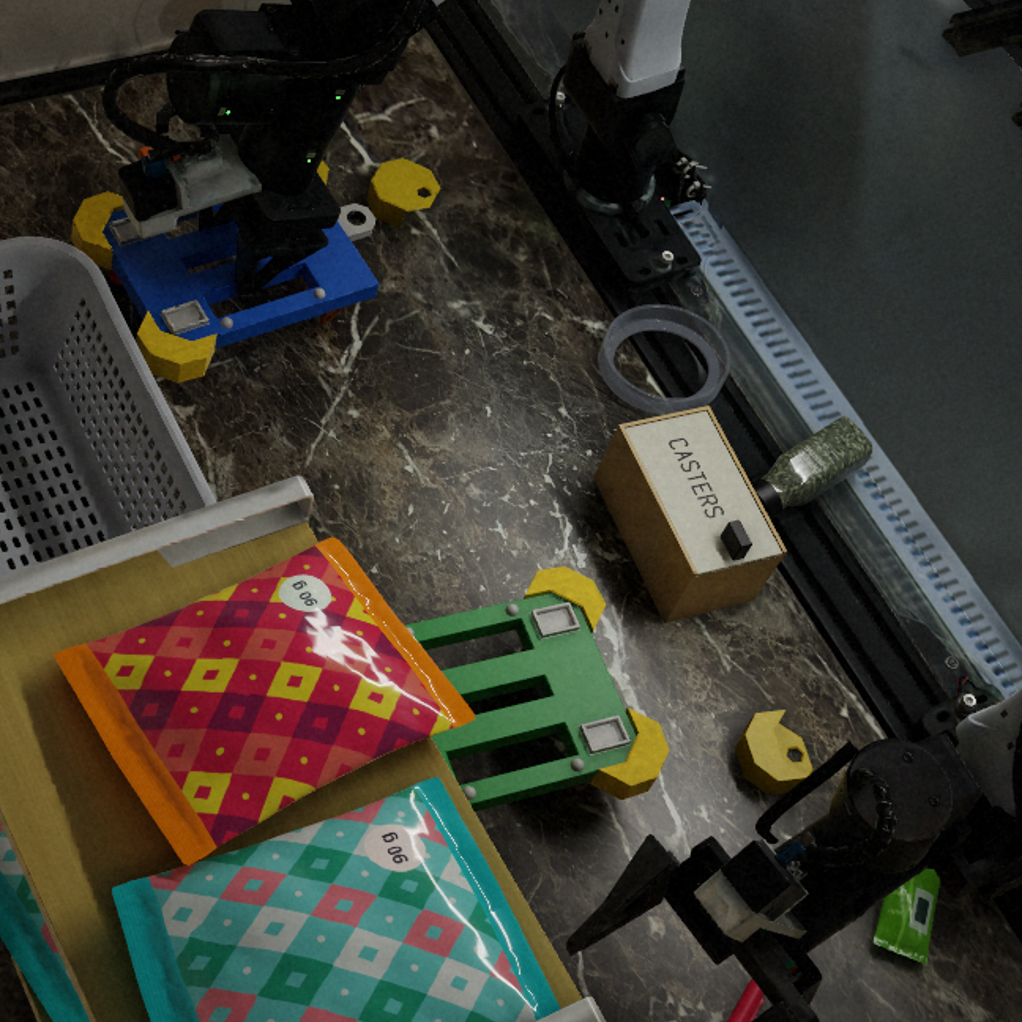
The span of the yellow octagonal block at column 401, row 190 from edge to edge is 0.05 metres.
The width across the box works out to 0.10 metres.
The 3D distance between the magenta candy bag at column 232, row 688 and the green dolly at column 600, row 756 comes to 0.42 metres.
Measured along its longest side, the box is about 0.15 metres.
Out of the box and the teal candy bag at column 402, row 902, closest to the camera is the teal candy bag.
The segment joining the box at column 719, row 549 and the teal candy bag at column 402, row 902 has a length of 0.56 metres.
